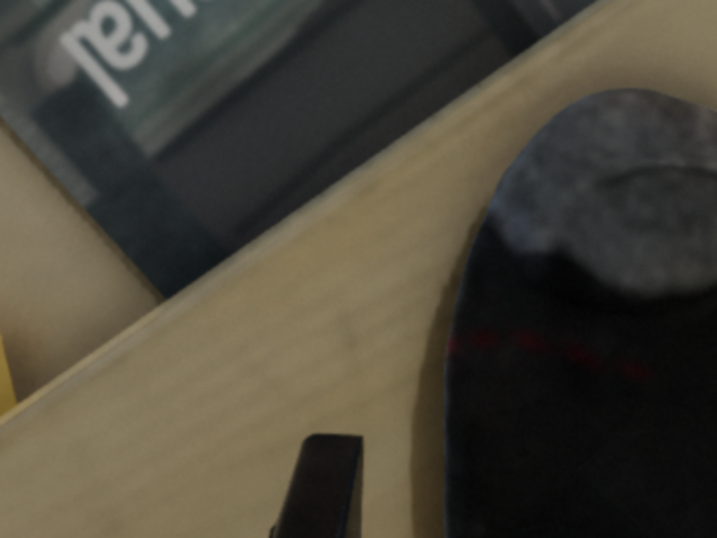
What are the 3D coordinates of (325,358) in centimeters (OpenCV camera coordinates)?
(-0.6, 1.6, 22.8)

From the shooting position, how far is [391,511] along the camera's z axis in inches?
9.21

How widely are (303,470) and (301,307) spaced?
0.289 ft

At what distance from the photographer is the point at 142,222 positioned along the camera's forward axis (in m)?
0.26

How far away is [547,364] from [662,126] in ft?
0.14

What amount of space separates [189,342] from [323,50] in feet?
0.20

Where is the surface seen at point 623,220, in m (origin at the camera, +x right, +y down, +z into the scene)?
(0.041, -0.007, 0.194)

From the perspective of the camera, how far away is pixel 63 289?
0.27 metres

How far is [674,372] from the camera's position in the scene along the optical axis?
0.20 meters

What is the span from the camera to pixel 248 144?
0.25 m

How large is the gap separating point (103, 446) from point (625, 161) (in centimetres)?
10.7

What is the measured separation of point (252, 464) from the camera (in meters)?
0.23

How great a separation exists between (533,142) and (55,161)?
0.10 meters

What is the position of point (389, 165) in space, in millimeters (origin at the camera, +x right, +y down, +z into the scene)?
(5, -17, 219)

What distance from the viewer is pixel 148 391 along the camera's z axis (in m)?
0.23

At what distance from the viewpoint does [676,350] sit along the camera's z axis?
0.662ft

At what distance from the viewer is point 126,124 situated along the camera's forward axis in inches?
10.06

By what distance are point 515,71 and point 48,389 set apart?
10.3 centimetres
